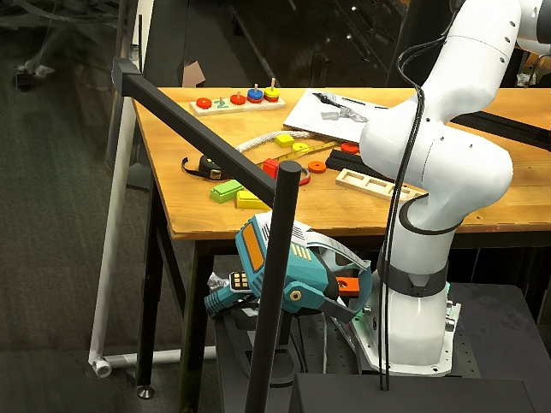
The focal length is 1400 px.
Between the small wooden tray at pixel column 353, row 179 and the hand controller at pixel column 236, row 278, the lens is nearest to the hand controller.
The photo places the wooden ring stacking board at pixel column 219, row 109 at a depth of 10 feet.
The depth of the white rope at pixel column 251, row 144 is 10 feet.
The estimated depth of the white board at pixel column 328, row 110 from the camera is 10 feet.
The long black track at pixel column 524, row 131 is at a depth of 10 feet.
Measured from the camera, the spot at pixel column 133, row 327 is 13 feet away.
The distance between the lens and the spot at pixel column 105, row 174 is 15 feet.
